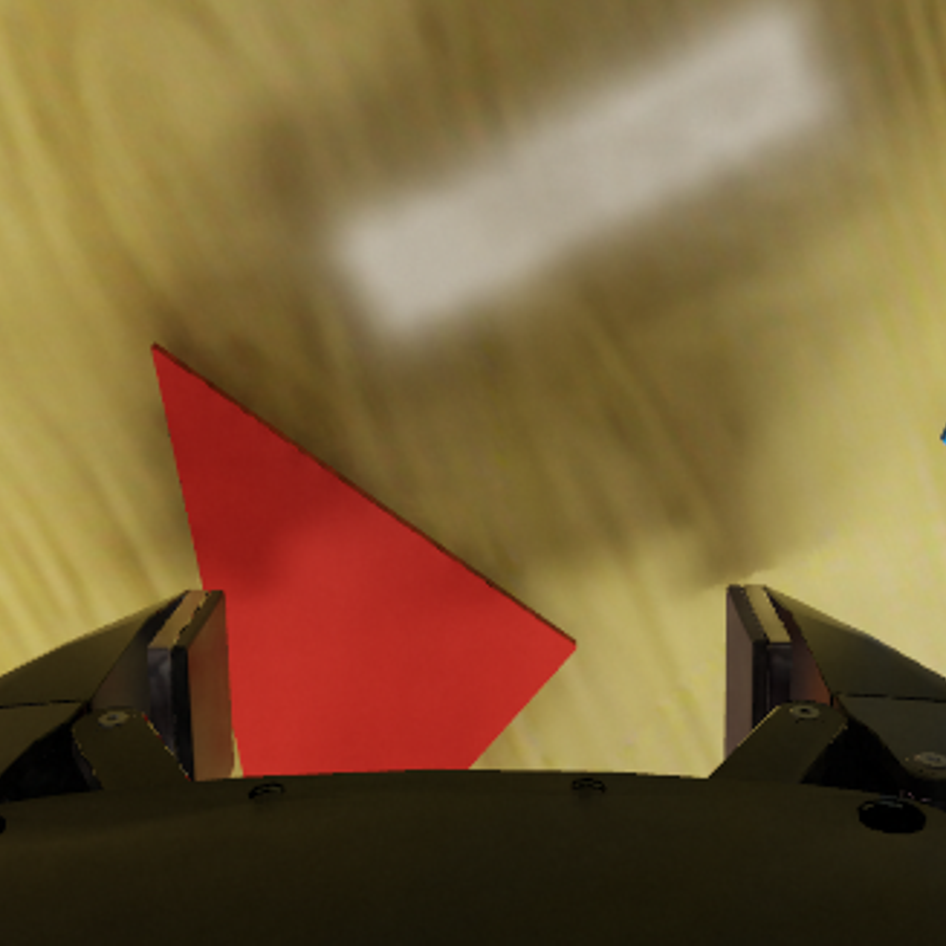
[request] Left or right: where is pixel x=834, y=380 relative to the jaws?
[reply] Right.
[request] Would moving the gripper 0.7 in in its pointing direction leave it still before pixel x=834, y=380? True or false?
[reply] True.
